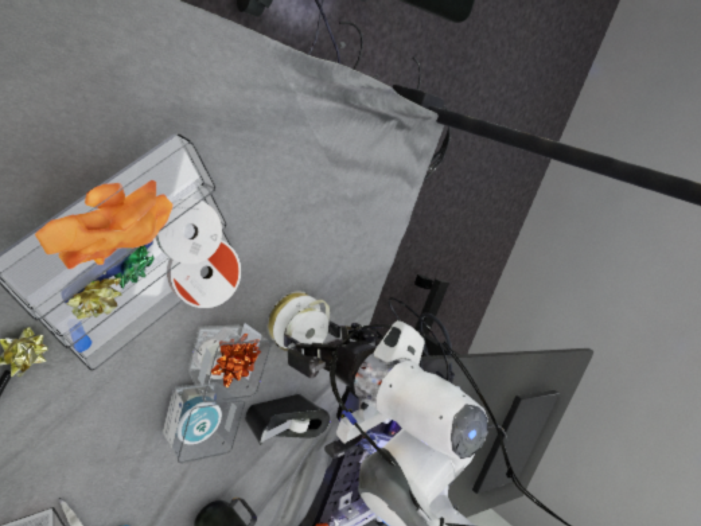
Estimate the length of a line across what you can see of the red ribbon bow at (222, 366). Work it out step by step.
Physical size: about 5.6 cm
Endpoints: (211, 373), (244, 355)
Apparent size = sqrt((244 - 211)^2 + (373 - 355)^2) = 38 px
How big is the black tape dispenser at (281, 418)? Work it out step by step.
Physical size: about 15.5 cm
Endpoints: (246, 423), (328, 413)
Apparent size = sqrt((328 - 246)^2 + (423 - 413)^2) = 83 px
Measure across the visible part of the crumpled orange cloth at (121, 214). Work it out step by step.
Physical size: about 15.1 cm
Endpoints: (45, 253), (164, 194)
Apparent size = sqrt((164 - 45)^2 + (253 - 194)^2) = 133 px
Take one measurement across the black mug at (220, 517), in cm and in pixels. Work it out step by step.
Physical size: about 11.2 cm
Endpoints: (196, 517), (256, 517)
Apparent size = 256 - 196 = 60 px
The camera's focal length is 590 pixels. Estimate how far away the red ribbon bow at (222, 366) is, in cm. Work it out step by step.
Distance from the camera = focal length * physical size / apparent size = 590 * 5.6 / 38 = 86.9 cm
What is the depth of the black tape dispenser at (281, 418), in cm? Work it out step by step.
Distance from the camera = focal length * physical size / apparent size = 590 * 15.5 / 83 = 110.2 cm
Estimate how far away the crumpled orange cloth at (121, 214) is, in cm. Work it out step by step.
Distance from the camera = focal length * physical size / apparent size = 590 * 15.1 / 133 = 67.0 cm
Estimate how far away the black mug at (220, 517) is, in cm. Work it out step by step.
Distance from the camera = focal length * physical size / apparent size = 590 * 11.2 / 60 = 110.1 cm
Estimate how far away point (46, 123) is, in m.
0.667
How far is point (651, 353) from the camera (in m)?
2.374
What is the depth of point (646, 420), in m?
2.373
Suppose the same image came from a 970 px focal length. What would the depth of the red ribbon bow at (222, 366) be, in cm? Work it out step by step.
Distance from the camera = focal length * physical size / apparent size = 970 * 5.6 / 38 = 142.9 cm
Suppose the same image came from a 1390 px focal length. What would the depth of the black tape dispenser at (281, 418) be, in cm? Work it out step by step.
Distance from the camera = focal length * physical size / apparent size = 1390 * 15.5 / 83 = 259.6 cm
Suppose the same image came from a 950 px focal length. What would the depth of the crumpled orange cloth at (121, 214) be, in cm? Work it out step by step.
Distance from the camera = focal length * physical size / apparent size = 950 * 15.1 / 133 = 107.9 cm
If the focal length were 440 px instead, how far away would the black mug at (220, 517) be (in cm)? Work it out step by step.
Distance from the camera = focal length * physical size / apparent size = 440 * 11.2 / 60 = 82.1 cm
